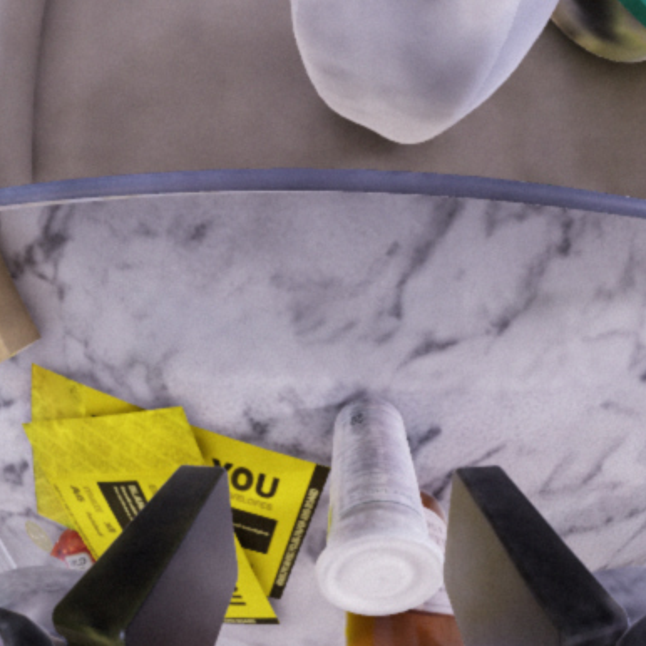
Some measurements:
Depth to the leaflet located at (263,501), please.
198 millimetres

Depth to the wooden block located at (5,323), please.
163 millimetres

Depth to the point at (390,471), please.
131 millimetres

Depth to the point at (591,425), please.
182 millimetres

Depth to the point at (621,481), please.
190 millimetres

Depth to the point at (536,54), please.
136 millimetres

